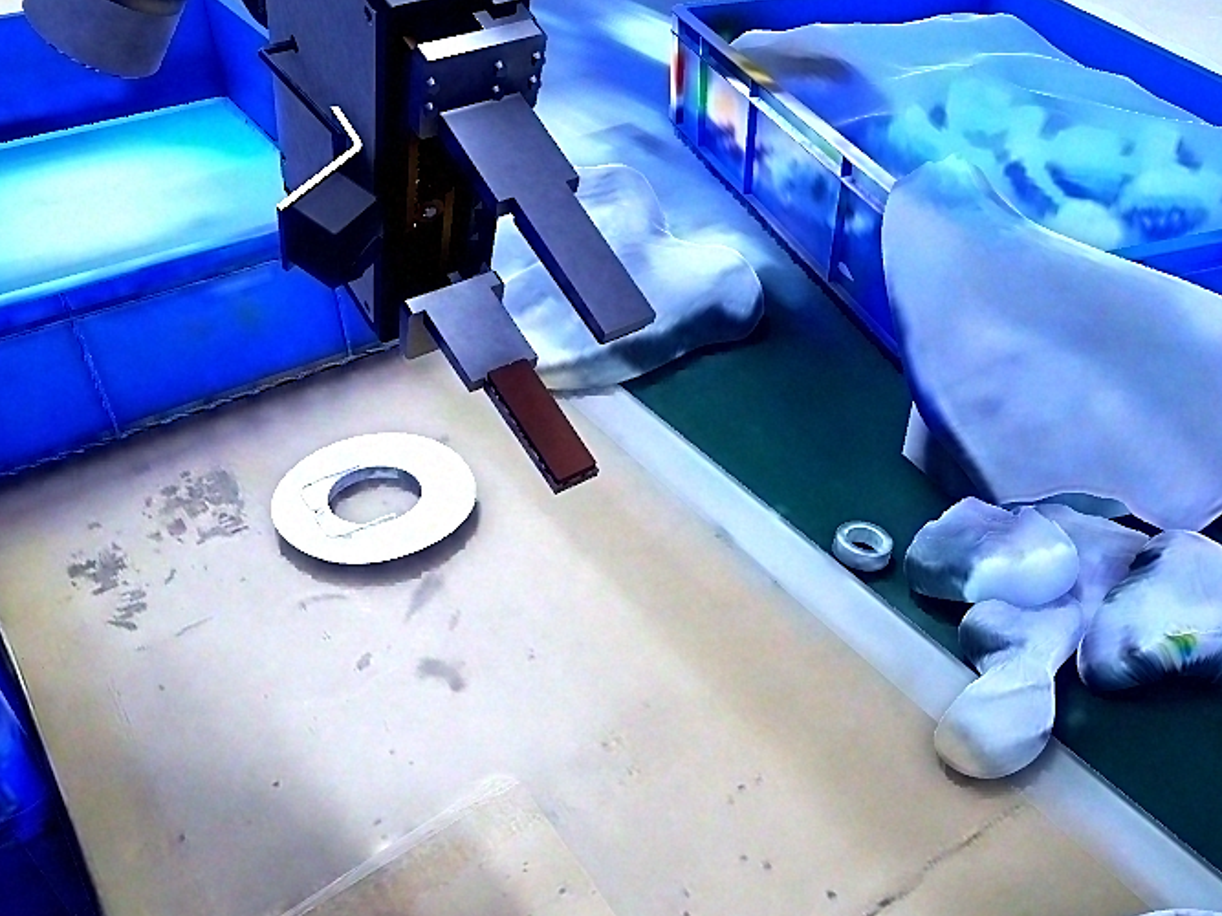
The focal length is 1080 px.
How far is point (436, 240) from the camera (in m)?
0.355
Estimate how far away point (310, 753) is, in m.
0.558
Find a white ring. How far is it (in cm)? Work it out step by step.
Position in the image: (433, 512)
Endpoints: (275, 522), (472, 473)
Size in pixels = √((472 - 275)² + (522 - 473)²) = 203 px
Physical size ≈ 12.7 cm
Depth = focal length · physical size / size in pixels = 1080 · 12.7 / 203 = 67.6 cm
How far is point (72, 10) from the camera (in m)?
0.431
